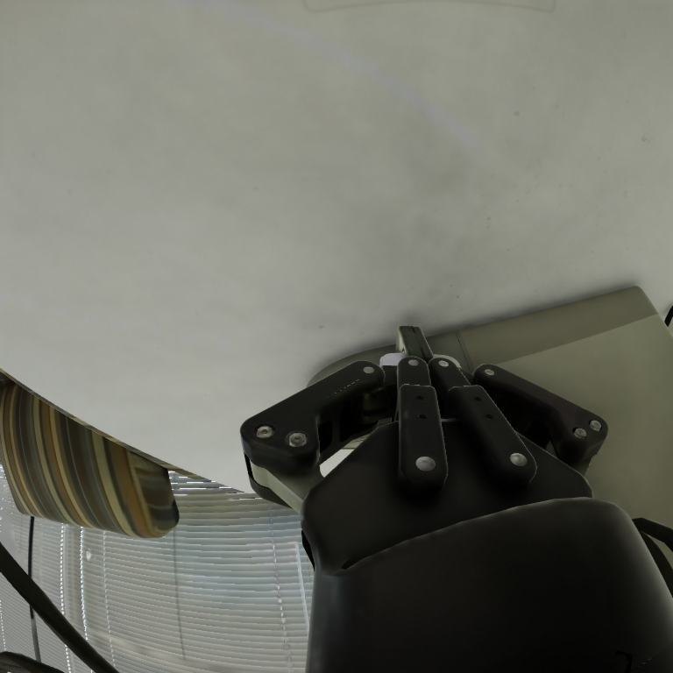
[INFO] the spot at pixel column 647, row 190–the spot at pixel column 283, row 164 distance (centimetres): 18.2
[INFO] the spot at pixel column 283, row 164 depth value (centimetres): 9.4
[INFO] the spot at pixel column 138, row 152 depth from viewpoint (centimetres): 7.9
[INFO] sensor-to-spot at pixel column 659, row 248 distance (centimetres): 14.2
